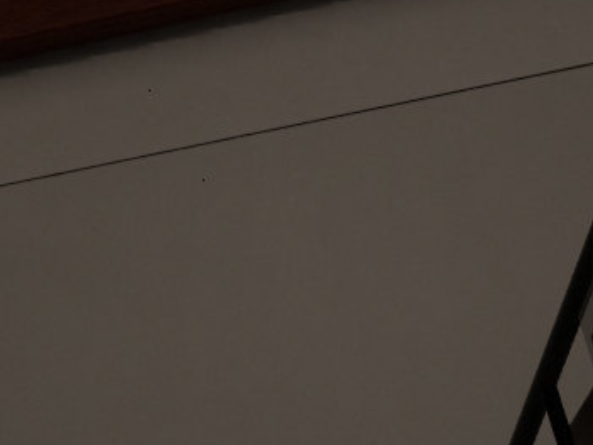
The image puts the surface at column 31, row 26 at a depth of 139 cm.
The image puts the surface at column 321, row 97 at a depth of 141 cm.
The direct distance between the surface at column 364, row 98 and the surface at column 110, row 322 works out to 12 cm.
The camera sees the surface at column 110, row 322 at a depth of 136 cm.
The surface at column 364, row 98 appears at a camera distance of 141 cm.
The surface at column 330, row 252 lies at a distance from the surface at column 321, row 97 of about 6 cm.
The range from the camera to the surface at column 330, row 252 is 139 cm.
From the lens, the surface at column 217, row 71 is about 141 cm away.
